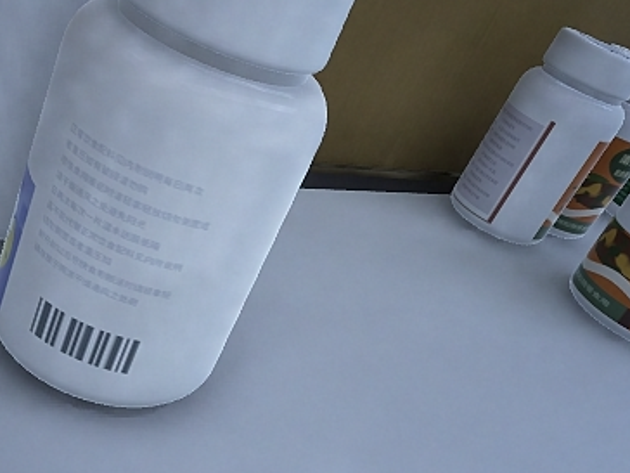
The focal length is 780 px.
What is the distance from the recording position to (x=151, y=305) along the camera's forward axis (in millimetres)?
134

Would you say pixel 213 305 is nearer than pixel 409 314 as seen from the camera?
Yes

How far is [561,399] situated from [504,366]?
0.061ft

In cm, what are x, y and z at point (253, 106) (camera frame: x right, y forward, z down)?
(-1.0, 12.3, -2.0)

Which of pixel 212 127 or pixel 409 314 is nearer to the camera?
pixel 212 127

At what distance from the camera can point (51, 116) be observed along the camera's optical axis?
0.130 meters

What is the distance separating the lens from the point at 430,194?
353mm

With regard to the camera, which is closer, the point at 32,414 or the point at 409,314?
the point at 32,414

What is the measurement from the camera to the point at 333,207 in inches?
11.45

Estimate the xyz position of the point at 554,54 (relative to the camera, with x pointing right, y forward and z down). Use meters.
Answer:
(0.093, 0.315, -0.070)

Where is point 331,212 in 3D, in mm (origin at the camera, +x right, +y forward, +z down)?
(6, 285, -9)

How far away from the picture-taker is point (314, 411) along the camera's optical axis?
17.6 centimetres

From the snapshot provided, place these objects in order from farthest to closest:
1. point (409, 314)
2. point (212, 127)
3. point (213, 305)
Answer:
1. point (409, 314)
2. point (213, 305)
3. point (212, 127)

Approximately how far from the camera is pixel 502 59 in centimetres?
35.9

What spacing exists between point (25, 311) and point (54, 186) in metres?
0.026

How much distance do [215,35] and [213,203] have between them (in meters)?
0.027

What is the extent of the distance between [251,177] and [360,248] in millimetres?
143

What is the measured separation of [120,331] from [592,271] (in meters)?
0.218

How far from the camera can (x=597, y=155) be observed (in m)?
0.325

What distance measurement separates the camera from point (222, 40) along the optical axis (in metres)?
0.119

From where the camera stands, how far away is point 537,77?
0.317 metres

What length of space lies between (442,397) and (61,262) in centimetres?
11.3

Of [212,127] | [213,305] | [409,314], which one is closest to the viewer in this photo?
[212,127]
